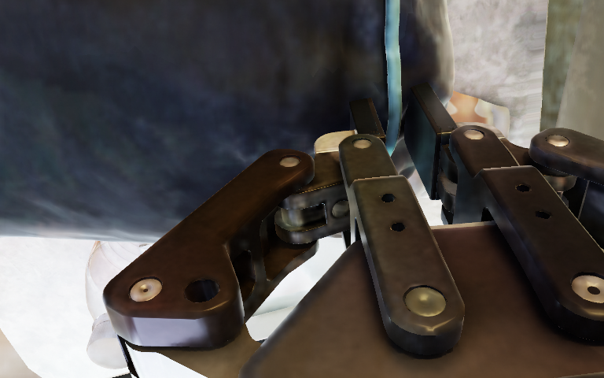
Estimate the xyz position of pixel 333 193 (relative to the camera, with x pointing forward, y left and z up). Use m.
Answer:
(0.123, -0.008, -0.001)

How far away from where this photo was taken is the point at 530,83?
1.383ft

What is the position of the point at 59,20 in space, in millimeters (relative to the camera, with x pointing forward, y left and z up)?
(141, 68, 47)

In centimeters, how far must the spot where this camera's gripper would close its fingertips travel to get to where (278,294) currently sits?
38.2

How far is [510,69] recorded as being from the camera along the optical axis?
41.4 cm

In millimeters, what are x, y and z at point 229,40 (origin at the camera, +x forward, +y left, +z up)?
(139, 20, 41)

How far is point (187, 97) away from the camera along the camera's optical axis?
14.2cm

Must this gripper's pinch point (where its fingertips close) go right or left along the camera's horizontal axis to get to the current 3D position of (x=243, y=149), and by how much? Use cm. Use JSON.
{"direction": "left", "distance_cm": 4.6}

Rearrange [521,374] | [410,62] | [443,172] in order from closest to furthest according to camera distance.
[521,374]
[443,172]
[410,62]

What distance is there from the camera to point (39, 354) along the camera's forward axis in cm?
55.6

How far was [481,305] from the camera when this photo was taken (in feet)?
0.27

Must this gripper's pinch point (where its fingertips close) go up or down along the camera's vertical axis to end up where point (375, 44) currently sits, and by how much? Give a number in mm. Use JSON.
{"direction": "up", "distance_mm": 19}

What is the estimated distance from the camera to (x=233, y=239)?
0.10 metres

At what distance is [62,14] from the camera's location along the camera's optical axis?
141 millimetres

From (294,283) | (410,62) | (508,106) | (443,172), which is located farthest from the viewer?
(294,283)

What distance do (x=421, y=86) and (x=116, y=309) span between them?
0.11 metres

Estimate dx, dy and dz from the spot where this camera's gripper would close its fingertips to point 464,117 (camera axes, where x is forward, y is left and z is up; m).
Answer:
(0.253, -0.108, 0.034)

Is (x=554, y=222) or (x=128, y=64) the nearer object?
(x=554, y=222)

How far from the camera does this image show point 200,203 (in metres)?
0.18

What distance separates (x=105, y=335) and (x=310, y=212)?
19.0 centimetres

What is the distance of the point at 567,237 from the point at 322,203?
0.181 ft

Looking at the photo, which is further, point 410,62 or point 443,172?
point 410,62

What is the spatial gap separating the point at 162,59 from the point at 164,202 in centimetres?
5.5

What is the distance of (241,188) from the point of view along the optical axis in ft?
0.37

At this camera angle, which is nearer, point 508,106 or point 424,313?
point 424,313

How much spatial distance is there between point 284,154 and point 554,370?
0.07 metres
